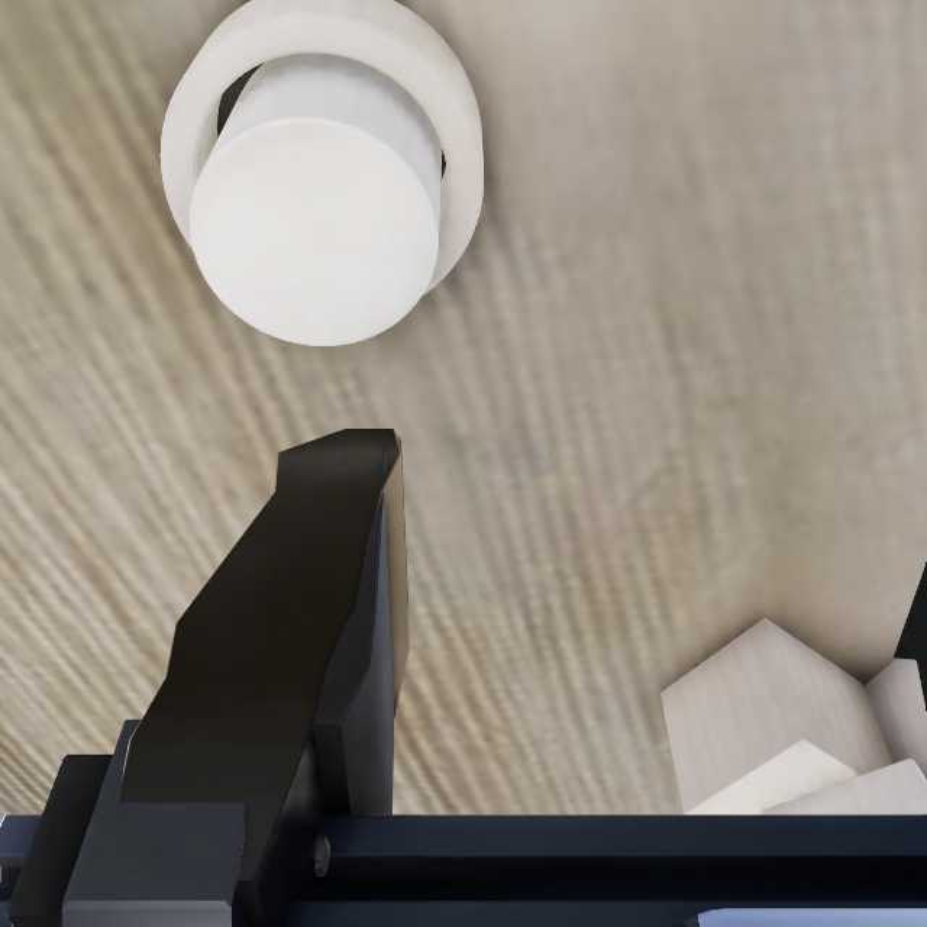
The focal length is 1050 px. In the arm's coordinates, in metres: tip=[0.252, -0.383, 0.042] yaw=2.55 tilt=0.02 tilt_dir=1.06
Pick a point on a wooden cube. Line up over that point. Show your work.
Wooden cube: pixel (737, 707)
Going straight down, the gripper lands at: (592, 236)
Gap right in the picture ≈ 0.032 m
Gap up in the picture ≈ -0.087 m
Picture right, in the arm's axes = (cos(yaw), sin(yaw)) = (cos(2.55), sin(2.55)) = (-0.830, 0.558)
Picture up, in the arm's axes = (-sin(yaw), cos(yaw)) = (-0.558, -0.830)
Move = gap right × picture right + gap up × picture up = 0.032 × (-0.830, 0.558) + (-0.087) × (-0.558, -0.830) = (0.022, 0.090) m
Target = tip + move = (0.252, -0.383) + (0.022, 0.090) = (0.274, -0.293) m
Distance to move = √(0.022² + 0.090²) = 0.093 m
Already lined up (within 0.02 m)? 0.093 ≥ 0.02, so no
